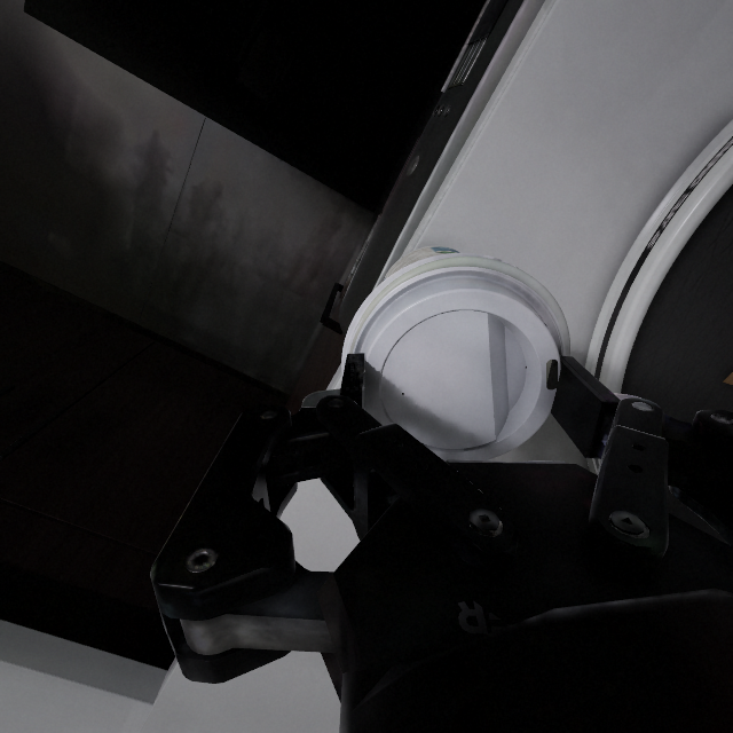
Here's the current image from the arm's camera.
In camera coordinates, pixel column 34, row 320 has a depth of 103 cm.
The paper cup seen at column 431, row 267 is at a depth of 15 cm.
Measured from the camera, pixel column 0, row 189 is 107 cm away.
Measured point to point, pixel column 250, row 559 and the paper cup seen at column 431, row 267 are 11 cm apart.
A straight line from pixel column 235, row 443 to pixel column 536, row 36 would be 26 cm long.
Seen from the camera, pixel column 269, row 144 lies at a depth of 101 cm.
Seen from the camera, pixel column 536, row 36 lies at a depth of 22 cm.
